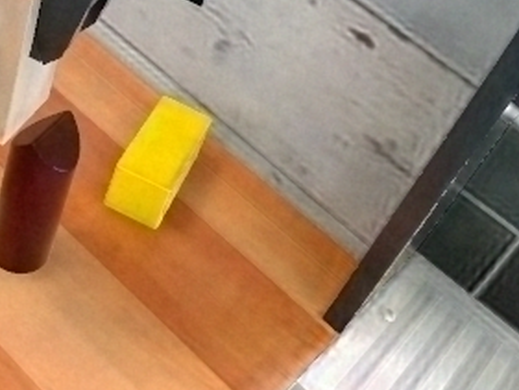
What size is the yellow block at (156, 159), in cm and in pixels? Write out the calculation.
Real size ≈ 6.5 cm
Edges: (125, 216), (186, 107)
Apparent size = √((186 - 125)² + (216 - 107)²) = 125 px
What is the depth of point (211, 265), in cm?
38.9
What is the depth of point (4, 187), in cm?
32.6
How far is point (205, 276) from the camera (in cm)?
38.3
